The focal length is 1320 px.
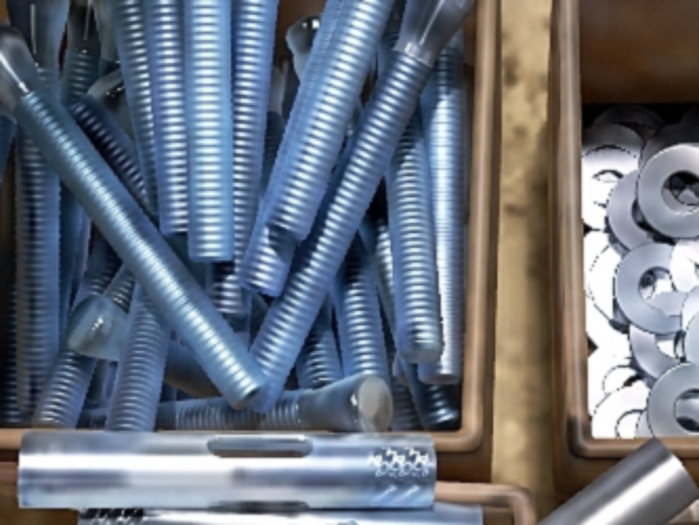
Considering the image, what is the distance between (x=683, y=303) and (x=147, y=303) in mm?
146

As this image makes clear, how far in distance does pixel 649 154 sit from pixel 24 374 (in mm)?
173

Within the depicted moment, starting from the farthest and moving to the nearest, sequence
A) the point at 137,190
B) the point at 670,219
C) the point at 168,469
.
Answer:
the point at 670,219, the point at 137,190, the point at 168,469

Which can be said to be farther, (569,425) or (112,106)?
(112,106)

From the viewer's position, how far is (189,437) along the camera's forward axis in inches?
8.85

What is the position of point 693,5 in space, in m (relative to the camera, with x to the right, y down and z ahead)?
(0.080, -0.060, 0.302)

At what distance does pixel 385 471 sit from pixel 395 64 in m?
0.074

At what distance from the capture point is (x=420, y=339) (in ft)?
0.775

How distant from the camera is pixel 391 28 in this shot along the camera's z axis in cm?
27.1

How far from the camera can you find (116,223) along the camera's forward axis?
0.247 meters

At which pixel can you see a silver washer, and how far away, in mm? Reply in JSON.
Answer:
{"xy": [653, 175], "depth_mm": 334}

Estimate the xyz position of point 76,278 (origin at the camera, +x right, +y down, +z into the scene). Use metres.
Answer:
(-0.064, 0.004, 0.313)

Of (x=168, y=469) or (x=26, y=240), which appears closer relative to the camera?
(x=168, y=469)

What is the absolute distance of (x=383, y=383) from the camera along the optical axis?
0.243 meters

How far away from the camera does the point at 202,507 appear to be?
8.90 inches

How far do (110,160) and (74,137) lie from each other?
0.014 m

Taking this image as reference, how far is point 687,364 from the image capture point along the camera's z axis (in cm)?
32.1

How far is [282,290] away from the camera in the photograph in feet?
0.810

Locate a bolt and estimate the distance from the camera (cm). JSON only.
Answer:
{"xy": [318, 124], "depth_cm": 23.3}
